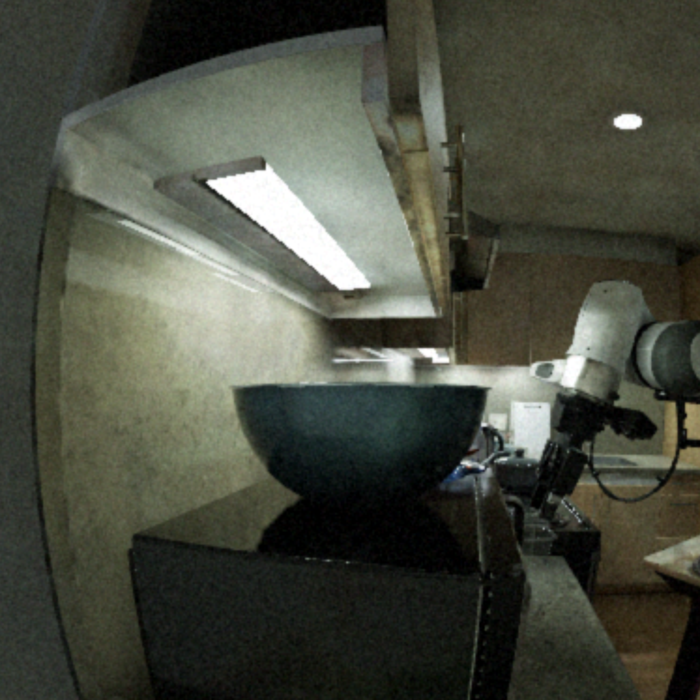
which farther the spot at (423,465) vs the spot at (231,551): the spot at (423,465)
distance from the blue bowl seen at (356,420) to the spot at (126,75): 17 in
nearer item, the spot at (105,15) vs the spot at (444,64): the spot at (105,15)
estimated 3D distance, the spot at (231,551) to the spot at (105,15): 21 in
